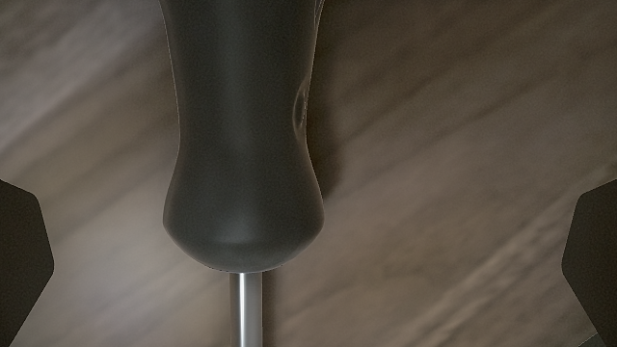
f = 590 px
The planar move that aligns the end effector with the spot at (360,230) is 1.1 cm to the right and 2.7 cm down.
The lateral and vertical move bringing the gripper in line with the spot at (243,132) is 1.0 cm to the left and 0.4 cm up.
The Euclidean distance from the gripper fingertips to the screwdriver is 2.1 cm.
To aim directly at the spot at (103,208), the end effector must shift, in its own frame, down.
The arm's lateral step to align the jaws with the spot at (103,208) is 4.2 cm to the left.
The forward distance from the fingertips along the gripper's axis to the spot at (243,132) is 2.2 cm.
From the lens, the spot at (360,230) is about 12.3 cm away.
